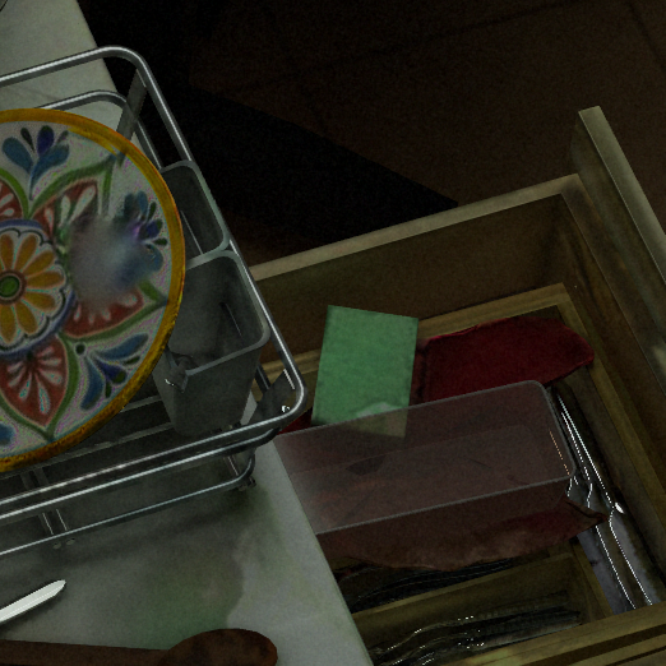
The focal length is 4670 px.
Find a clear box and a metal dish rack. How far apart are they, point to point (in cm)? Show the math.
Clear box: pixel (371, 500), depth ≈ 331.9 cm
Metal dish rack: pixel (254, 436), depth ≈ 314.3 cm
Difference across the image ≈ 10.8 cm
Depth difference = 331.9 - 314.3 = 17.6 cm
Straight-line distance = sqrt(difference across the image^2 + depth difference^2) = sqrt(10.8^2 + 17.6^2) = 20.6 cm
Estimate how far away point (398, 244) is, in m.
3.463
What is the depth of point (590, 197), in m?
3.488
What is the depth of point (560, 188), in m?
3.489
